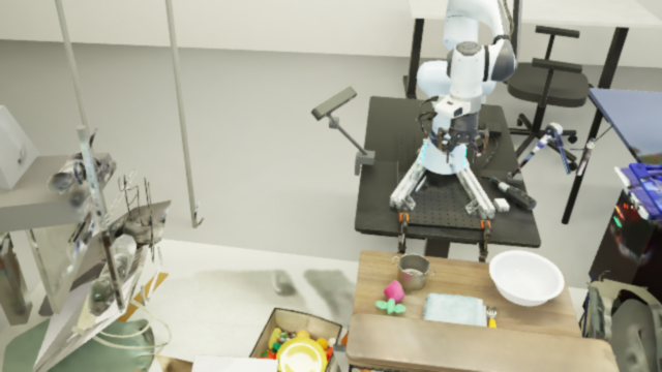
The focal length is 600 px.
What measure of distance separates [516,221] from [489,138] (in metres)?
0.561

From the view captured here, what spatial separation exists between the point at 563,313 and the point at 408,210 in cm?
58.2

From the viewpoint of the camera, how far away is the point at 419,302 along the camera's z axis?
1716 millimetres

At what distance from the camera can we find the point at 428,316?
164.3cm

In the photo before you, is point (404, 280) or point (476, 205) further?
point (476, 205)

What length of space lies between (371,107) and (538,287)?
3.892 feet

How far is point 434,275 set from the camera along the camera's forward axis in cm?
181.3

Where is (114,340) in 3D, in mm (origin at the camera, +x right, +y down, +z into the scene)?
(-877, 626, 2415)

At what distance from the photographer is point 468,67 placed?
155.2 centimetres

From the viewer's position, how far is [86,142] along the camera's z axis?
1.707 m

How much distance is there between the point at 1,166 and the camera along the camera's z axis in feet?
6.073

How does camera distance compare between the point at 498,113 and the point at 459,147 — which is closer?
the point at 459,147

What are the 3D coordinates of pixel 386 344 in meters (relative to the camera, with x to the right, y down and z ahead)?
(0.132, 0.377, 1.419)

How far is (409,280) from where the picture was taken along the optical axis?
1.733m

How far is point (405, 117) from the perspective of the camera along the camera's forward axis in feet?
8.532

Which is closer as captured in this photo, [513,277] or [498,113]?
[513,277]

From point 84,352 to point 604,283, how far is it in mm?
2011
